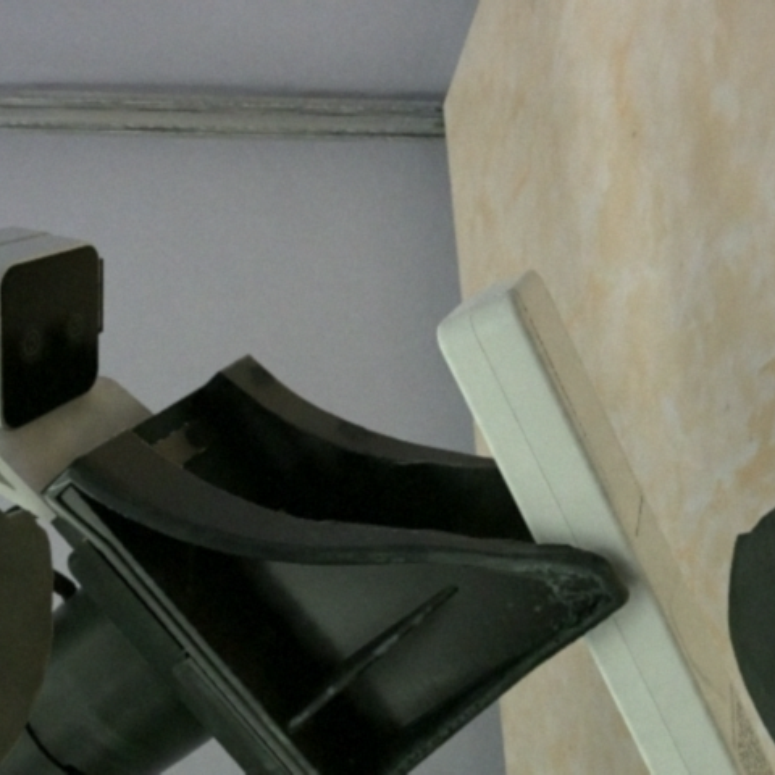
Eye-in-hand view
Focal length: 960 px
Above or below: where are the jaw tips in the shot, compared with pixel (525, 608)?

Above.

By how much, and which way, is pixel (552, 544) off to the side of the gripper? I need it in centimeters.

3 right

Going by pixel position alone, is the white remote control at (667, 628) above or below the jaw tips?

Below.

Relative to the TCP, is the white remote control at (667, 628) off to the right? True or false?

True.

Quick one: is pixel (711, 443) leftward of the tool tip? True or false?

False.

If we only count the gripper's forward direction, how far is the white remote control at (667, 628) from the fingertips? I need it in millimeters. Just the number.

94

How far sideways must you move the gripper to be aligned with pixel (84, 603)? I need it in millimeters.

83 left

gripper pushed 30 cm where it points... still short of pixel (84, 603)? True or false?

False.

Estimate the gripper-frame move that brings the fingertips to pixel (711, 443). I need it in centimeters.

13 right, 11 down, 28 forward

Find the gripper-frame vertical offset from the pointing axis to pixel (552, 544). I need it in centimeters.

6 down

